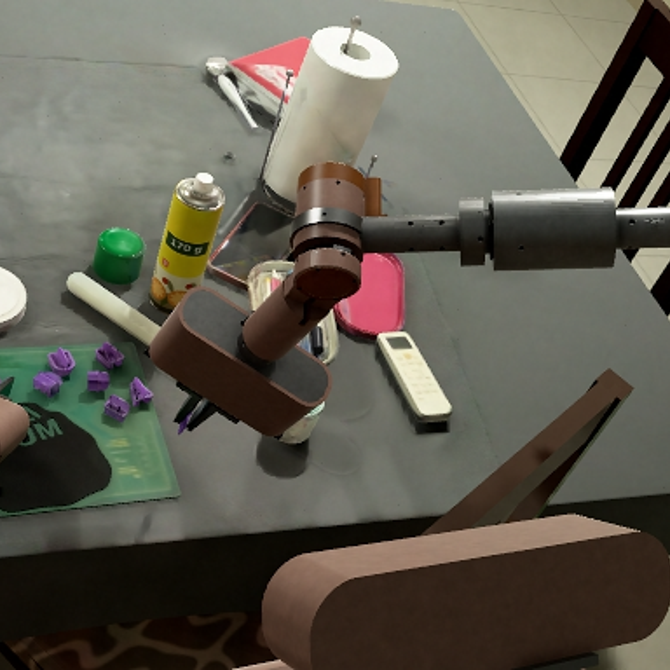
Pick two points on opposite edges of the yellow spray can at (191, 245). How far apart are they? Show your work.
True size ≈ 5.7 cm
Endpoints: (162, 238), (210, 250)
Size in pixels = √((210 - 162)² + (250 - 238)²) = 49 px
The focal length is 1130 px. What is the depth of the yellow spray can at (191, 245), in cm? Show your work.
Distance = focal length × true size / size in pixels = 1130 × 5.7 / 49 = 131.4 cm
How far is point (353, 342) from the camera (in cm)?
142.4
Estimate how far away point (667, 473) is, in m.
1.425
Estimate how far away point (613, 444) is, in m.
1.434
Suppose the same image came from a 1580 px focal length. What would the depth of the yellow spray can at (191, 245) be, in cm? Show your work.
Distance = focal length × true size / size in pixels = 1580 × 5.7 / 49 = 183.8 cm
